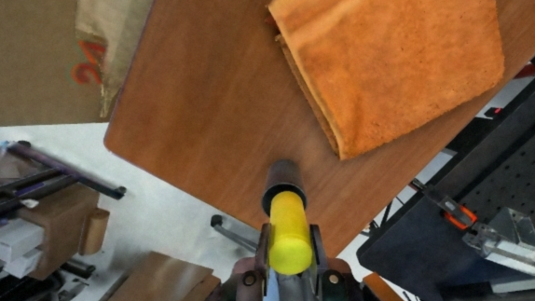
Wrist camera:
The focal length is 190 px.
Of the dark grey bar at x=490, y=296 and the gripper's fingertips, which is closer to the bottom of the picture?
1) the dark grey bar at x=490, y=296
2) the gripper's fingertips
1)
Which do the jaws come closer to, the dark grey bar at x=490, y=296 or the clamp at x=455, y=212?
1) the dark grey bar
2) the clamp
2)
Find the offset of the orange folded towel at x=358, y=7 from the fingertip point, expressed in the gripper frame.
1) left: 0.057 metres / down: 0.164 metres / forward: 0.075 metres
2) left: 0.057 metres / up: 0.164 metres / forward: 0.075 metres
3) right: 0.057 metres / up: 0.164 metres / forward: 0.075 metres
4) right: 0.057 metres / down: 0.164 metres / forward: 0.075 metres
3)
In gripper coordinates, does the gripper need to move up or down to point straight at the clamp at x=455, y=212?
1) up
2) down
2)
